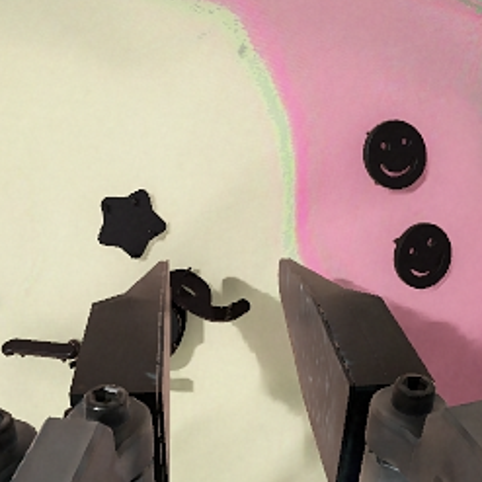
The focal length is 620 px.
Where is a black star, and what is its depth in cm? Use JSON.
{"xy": [135, 235], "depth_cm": 15.0}
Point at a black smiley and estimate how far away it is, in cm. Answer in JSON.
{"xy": [434, 258], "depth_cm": 16.4}
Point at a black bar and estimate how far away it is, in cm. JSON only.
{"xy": [49, 348], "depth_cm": 15.0}
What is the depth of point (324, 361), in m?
0.09
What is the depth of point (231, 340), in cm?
16.2
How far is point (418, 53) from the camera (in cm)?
15.1
